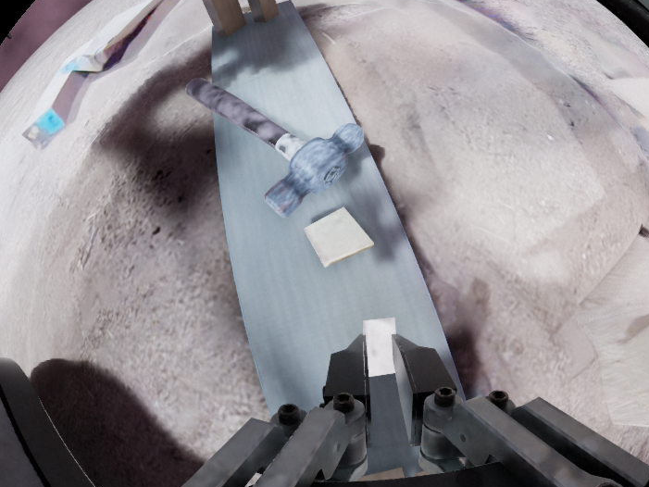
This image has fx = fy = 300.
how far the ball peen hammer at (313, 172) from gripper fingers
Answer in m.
0.129 m.
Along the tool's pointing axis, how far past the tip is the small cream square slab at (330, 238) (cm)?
7.9 cm.
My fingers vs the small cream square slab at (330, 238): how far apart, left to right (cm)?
Left 2.8 cm.
